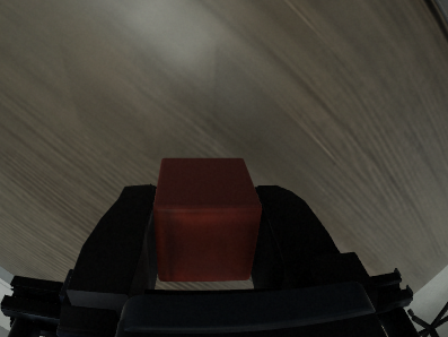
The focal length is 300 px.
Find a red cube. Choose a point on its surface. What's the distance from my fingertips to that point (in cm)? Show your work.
Where the fingertips would meet: at (203, 215), depth ≈ 10.0 cm
Red cube: at (203, 236), depth ≈ 8.2 cm
Ahead = object depth − fingertip depth = 8.2 − 10.0 = -1.8 cm
Right of the fingertips ≈ -0.1 cm
Down from the fingertips ≈ 0.3 cm
Total distance = √(ahead² + right² + down²) = √((-1.8)² + (-0.1)² + 0.3²) = 1.8 cm
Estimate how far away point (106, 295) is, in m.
0.049
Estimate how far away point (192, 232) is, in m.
0.081
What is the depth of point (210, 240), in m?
0.082
